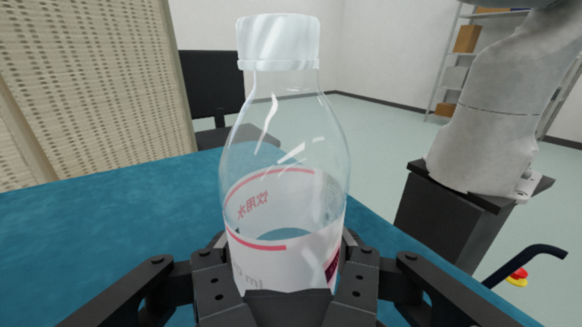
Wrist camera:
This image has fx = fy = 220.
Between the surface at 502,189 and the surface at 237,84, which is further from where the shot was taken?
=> The surface at 237,84
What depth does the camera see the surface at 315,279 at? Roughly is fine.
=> ~10 cm
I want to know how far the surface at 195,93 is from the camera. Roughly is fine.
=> ~139 cm
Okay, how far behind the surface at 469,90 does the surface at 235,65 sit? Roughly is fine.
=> ~109 cm
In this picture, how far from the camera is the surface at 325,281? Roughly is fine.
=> ~11 cm
